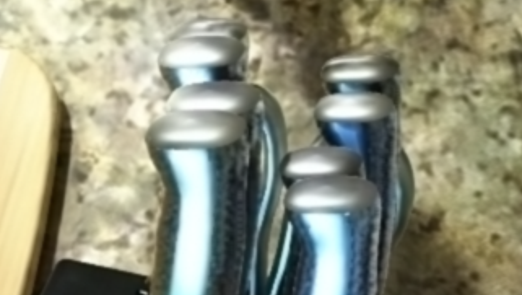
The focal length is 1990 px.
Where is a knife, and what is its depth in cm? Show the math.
Location: (195, 255)
Opposite edges: (161, 208), (245, 208)
Span in the image = 245 - 161 = 84 px
Real span ≈ 2.5 cm
Distance = focal length · real span / span in the image = 1990 · 2.5 / 84 = 59.2 cm
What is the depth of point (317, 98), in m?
0.923
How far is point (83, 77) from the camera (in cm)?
93.6
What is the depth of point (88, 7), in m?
0.952
